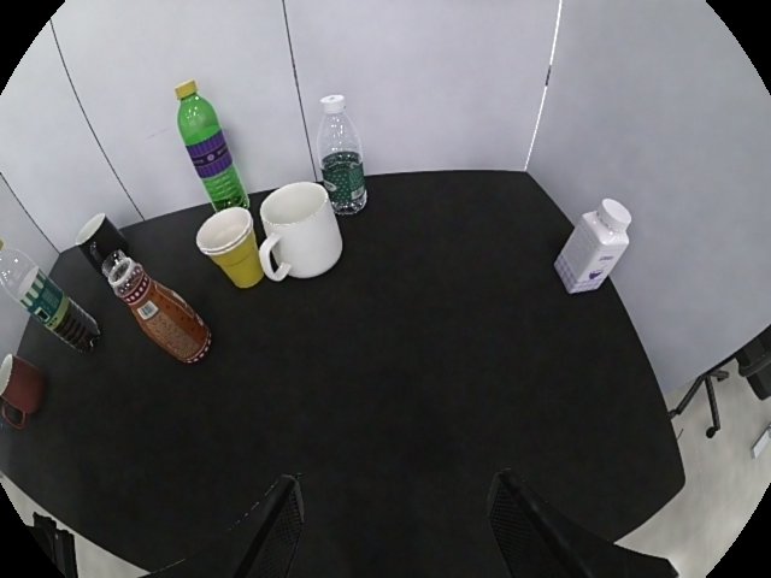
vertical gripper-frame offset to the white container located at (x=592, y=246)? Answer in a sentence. Viewed through the wrist-mounted camera, the white container located at (x=592, y=246) is displaced vertically from the gripper's boresight by 9.2 cm up.
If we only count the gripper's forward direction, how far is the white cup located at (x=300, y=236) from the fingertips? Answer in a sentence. The white cup located at (x=300, y=236) lies ahead of the gripper tips, along the gripper axis, by 24.4 cm.
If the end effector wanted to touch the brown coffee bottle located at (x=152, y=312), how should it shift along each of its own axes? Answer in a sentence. In the end effector's own frame, reaching the brown coffee bottle located at (x=152, y=312) takes a move of 22.9 cm left, 3.0 cm up and 14.4 cm forward.
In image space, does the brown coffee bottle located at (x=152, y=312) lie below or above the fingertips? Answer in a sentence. In the photo, the brown coffee bottle located at (x=152, y=312) is above the fingertips.
